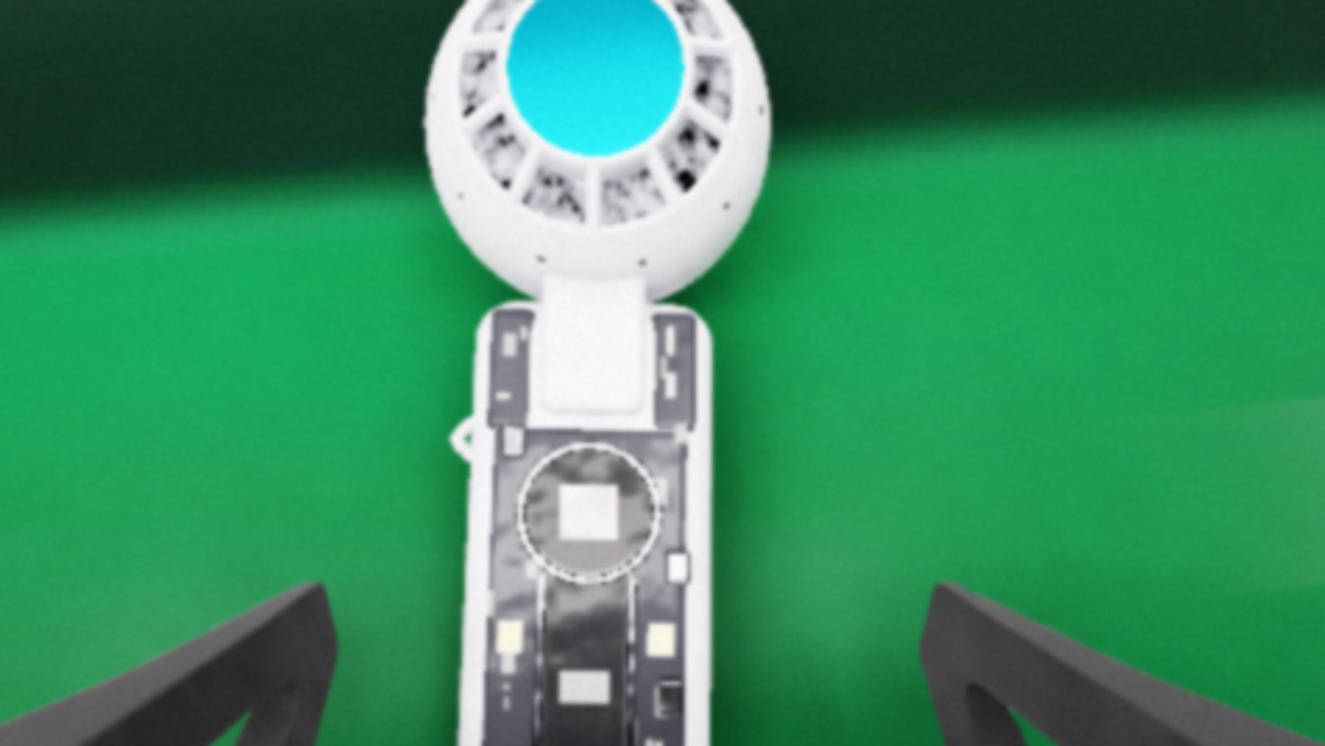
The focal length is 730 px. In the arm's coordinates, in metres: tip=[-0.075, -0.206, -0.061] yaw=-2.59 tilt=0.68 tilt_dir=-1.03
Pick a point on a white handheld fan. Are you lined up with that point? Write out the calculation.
White handheld fan: at (597, 68)
Going straight down, the gripper lands at: (626, 613)
Error right in the picture ~ -0.005 m
Error up in the picture ~ 0.083 m
Picture right, in the arm's axes = (cos(yaw), sin(yaw)) = (cos(-2.59), sin(-2.59)) = (-0.852, -0.524)
Picture up, in the arm's axes = (-sin(yaw), cos(yaw)) = (0.524, -0.852)
Move = error right * picture right + error up * picture up = -0.005 * (-0.852, -0.524) + 0.083 * (0.524, -0.852) = (0.048, -0.068) m
New position = tip + move = (-0.075, -0.206) + (0.048, -0.068) = (-0.027, -0.274) m
Length of the move = sqrt(0.048**2 + (-0.068)**2) = 0.083 m
Lined up (within 0.02 m)? 0.083 >= 0.02, so no
